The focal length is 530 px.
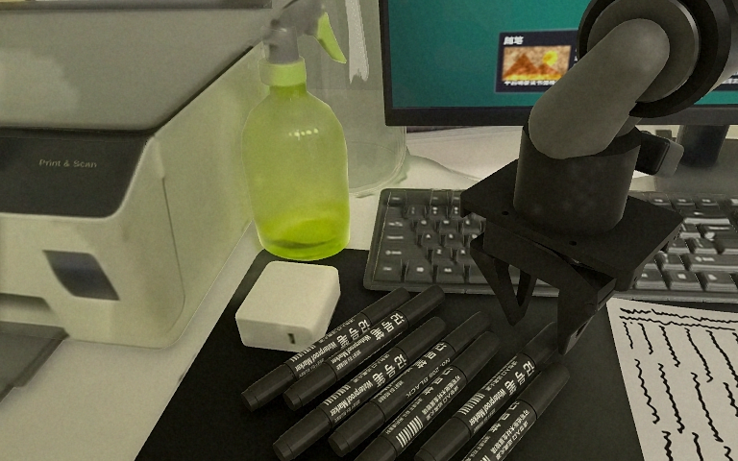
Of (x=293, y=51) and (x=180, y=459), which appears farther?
(x=293, y=51)

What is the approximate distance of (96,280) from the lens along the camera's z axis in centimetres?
33.7

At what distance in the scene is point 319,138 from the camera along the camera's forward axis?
39.2cm

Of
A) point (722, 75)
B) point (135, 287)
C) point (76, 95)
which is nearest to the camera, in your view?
point (722, 75)

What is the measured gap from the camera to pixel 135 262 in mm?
328

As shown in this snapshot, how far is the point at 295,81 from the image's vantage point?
1.277 feet

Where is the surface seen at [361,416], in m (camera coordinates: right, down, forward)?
(-0.004, 0.106, 0.304)

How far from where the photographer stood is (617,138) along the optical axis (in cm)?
25.9

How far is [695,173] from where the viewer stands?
20.19 inches

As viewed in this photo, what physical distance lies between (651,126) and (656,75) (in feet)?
1.396

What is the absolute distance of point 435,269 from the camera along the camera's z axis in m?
0.412

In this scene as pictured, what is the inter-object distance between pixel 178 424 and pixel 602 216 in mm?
271

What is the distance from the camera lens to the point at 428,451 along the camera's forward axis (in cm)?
28.5

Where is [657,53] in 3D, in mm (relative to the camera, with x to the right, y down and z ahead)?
(104, -64, 192)

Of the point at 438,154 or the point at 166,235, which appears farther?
the point at 438,154

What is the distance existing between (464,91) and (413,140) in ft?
0.560

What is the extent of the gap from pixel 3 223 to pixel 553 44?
39.8cm
